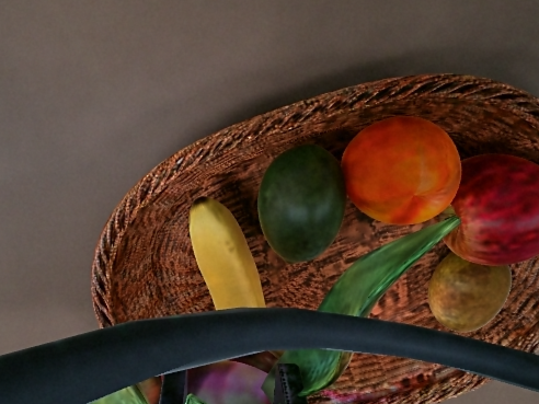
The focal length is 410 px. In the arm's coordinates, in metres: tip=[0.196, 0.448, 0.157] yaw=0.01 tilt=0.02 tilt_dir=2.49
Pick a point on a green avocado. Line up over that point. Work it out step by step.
Green avocado: pixel (300, 215)
Where the gripper would land: (225, 190)
Error right in the picture ≈ 0.047 m
Error up in the picture ≈ 0.005 m (as if seen from straight overhead; perspective puts the point's pixel below the landing spot)
Picture right, in the arm's axes = (cos(yaw), sin(yaw)) = (cos(0.01), sin(0.01)) = (1.000, 0.010)
Picture up, in the arm's axes = (-sin(yaw), cos(yaw)) = (-0.010, 1.000)
Move = error right × picture right + error up × picture up = 0.047 × (1.000, 0.010) + 0.005 × (-0.010, 1.000) = (0.047, 0.005) m
New position = tip + move = (0.196, 0.448) + (0.047, 0.005) = (0.243, 0.453) m
Length of the move = √(0.047² + 0.005²) = 0.047 m
Lined up to begin with (within 0.02 m)? 0.047 ≥ 0.02, so no
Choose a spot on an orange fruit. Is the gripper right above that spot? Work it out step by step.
Orange fruit: pixel (379, 177)
Where the gripper would land: (225, 190)
Error right in the picture ≈ 0.090 m
Error up in the picture ≈ 0.031 m
Picture right, in the arm's axes = (cos(yaw), sin(yaw)) = (cos(0.01), sin(0.01)) = (1.000, 0.010)
Picture up, in the arm's axes = (-sin(yaw), cos(yaw)) = (-0.010, 1.000)
Move = error right × picture right + error up × picture up = 0.090 × (1.000, 0.010) + 0.031 × (-0.010, 1.000) = (0.090, 0.032) m
New position = tip + move = (0.196, 0.448) + (0.090, 0.032) = (0.286, 0.480) m
Length of the move = √(0.090² + 0.032²) = 0.096 m
Lined up (within 0.02 m)? 0.096 ≥ 0.02, so no
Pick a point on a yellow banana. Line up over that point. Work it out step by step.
Yellow banana: pixel (237, 269)
Where the gripper would land: (225, 190)
Error right in the picture ≈ 0.009 m
Error up in the picture ≈ -0.043 m
Picture right, in the arm's axes = (cos(yaw), sin(yaw)) = (cos(0.01), sin(0.01)) = (1.000, 0.010)
Picture up, in the arm's axes = (-sin(yaw), cos(yaw)) = (-0.010, 1.000)
Move = error right × picture right + error up × picture up = 0.009 × (1.000, 0.010) + (-0.043) × (-0.010, 1.000) = (0.009, -0.043) m
New position = tip + move = (0.196, 0.448) + (0.009, -0.043) = (0.205, 0.405) m
Length of the move = √(0.009² + (-0.043)²) = 0.044 m
Lined up to begin with (within 0.02 m)? 0.044 ≥ 0.02, so no
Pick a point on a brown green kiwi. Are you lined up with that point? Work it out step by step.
Brown green kiwi: pixel (457, 291)
Where the gripper would land: (225, 190)
Error right in the picture ≈ 0.164 m
Error up in the picture ≈ -0.060 m
Picture right, in the arm's axes = (cos(yaw), sin(yaw)) = (cos(0.01), sin(0.01)) = (1.000, 0.010)
Picture up, in the arm's axes = (-sin(yaw), cos(yaw)) = (-0.010, 1.000)
Move = error right × picture right + error up × picture up = 0.164 × (1.000, 0.010) + (-0.060) × (-0.010, 1.000) = (0.165, -0.058) m
New position = tip + move = (0.196, 0.448) + (0.165, -0.058) = (0.361, 0.390) m
Length of the move = √(0.165² + (-0.058)²) = 0.175 m
Lined up (within 0.02 m)? 0.175 ≥ 0.02, so no
